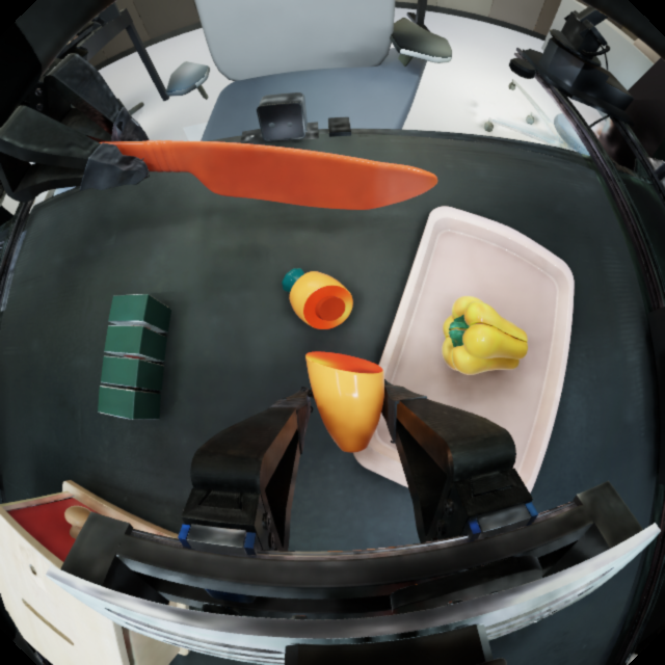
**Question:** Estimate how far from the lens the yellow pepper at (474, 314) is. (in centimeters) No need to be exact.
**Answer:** Approximately 17 cm.

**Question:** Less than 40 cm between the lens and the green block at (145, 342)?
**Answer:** Yes

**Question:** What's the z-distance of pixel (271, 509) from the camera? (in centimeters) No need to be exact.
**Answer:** 10 cm or so.

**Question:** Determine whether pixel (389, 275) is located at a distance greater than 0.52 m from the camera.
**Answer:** No

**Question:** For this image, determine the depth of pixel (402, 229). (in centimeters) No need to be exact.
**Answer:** Roughly 24 cm.

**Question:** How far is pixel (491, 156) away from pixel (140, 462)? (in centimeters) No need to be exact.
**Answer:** Approximately 45 cm.

